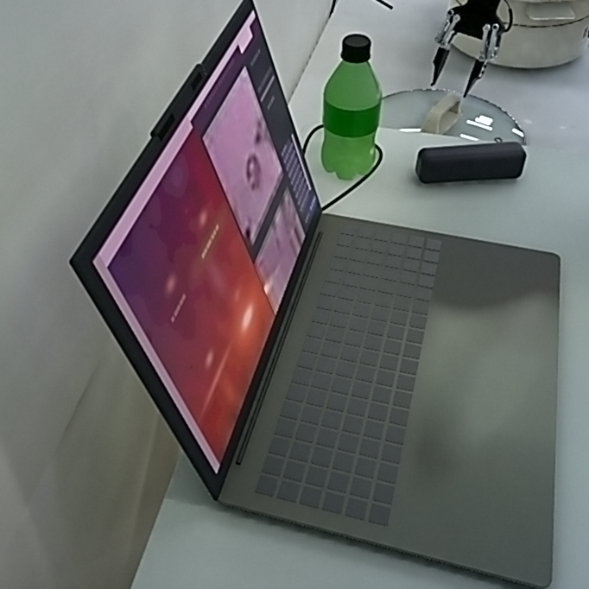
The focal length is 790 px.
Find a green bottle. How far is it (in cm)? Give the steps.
Location: (363, 87)
Edges: (348, 180), (355, 33)
Apparent span = √((355 − 348)² + (180 − 33)²) = 147 px
True span ≈ 16.8 cm
Distance from the camera = focal length × true span ÷ apparent span = 790 × 16.8 ÷ 147 = 90.3 cm
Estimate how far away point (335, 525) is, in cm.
59.6
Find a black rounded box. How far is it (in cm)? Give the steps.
Location: (428, 164)
Edges: (415, 166), (525, 159)
Apparent span = √((525 − 415)² + (166 − 159)²) = 110 px
True span ≈ 12.5 cm
Distance from the camera = focal length × true span ÷ apparent span = 790 × 12.5 ÷ 110 = 89.8 cm
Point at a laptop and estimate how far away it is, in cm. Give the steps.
Location: (384, 433)
Edges: (133, 164), (553, 519)
Apparent span = √((553 − 133)² + (519 − 164)²) = 550 px
True span ≈ 41.5 cm
Distance from the camera = focal length × true span ÷ apparent span = 790 × 41.5 ÷ 550 = 59.6 cm
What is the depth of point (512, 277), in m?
0.785
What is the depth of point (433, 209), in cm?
88.6
